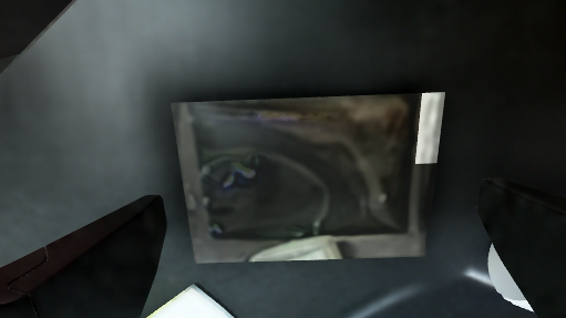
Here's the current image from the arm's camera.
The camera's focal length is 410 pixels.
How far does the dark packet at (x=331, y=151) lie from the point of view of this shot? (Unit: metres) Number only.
0.125
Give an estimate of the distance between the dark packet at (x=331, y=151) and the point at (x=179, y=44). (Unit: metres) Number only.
0.055
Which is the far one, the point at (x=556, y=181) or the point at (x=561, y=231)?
point at (x=556, y=181)
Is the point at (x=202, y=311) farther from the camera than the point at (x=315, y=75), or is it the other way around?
point at (x=202, y=311)
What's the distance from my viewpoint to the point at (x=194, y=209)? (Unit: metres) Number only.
0.137
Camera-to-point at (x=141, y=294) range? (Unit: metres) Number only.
0.094
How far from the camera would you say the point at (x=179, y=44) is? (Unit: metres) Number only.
0.120
